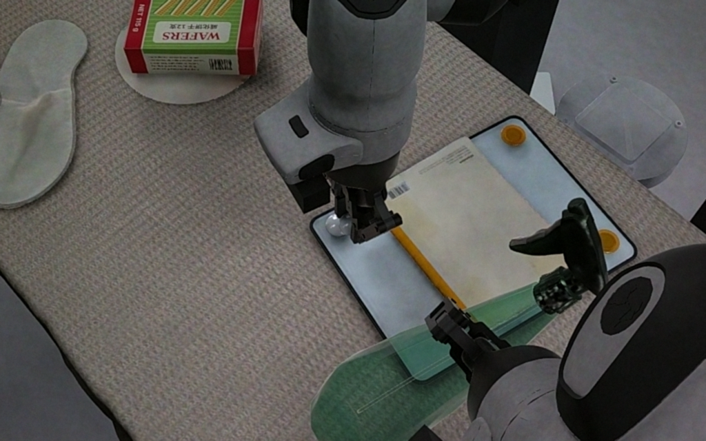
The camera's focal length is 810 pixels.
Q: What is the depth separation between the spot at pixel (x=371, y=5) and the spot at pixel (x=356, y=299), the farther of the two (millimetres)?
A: 331 millimeters
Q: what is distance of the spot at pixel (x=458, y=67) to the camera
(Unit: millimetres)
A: 1034 millimeters
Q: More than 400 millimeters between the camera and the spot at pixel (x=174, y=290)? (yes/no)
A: Yes
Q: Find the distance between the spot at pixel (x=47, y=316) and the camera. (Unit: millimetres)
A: 858 millimeters
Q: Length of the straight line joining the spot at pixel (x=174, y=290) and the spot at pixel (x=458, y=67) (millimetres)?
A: 455 millimeters
